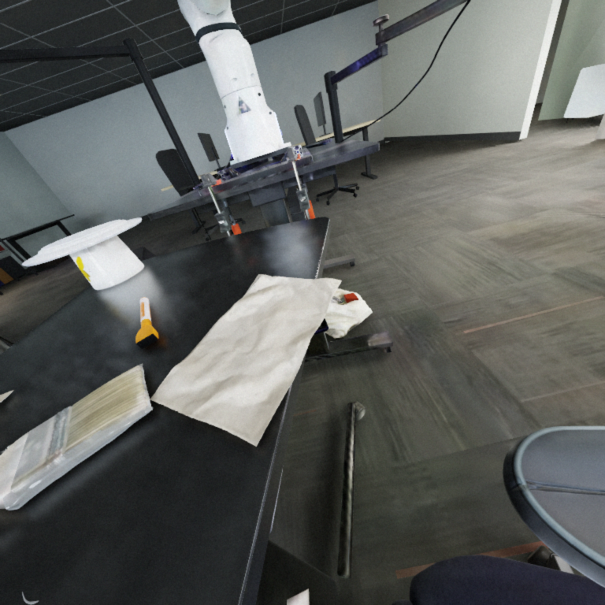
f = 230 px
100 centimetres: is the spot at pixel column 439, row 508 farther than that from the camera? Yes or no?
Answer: No.
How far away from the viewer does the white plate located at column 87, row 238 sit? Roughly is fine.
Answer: Depth: 37 centimetres.
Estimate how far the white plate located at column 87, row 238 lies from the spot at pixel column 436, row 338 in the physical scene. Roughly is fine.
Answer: Close to 114 centimetres.
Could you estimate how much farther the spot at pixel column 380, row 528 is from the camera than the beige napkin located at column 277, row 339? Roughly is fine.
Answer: It's 40 centimetres farther away.
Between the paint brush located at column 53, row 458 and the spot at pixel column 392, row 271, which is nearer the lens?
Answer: That's the paint brush located at column 53, row 458.
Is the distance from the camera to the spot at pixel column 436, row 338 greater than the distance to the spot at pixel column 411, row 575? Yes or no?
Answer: Yes.
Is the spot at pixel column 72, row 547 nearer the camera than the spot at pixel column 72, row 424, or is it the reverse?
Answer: Should be the spot at pixel column 72, row 547.
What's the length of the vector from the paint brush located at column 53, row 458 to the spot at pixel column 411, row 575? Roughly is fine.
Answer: It's about 75 centimetres.
